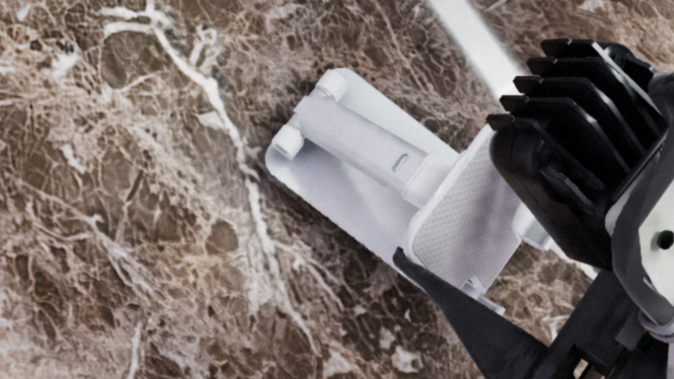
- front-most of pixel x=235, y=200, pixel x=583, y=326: pixel x=583, y=326
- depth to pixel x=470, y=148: 23.7 centimetres
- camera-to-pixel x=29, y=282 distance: 29.8 centimetres
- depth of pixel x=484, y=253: 28.6 centimetres
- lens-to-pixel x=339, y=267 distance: 32.1 centimetres
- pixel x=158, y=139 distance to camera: 31.2 centimetres
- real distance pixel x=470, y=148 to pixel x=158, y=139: 15.8 centimetres
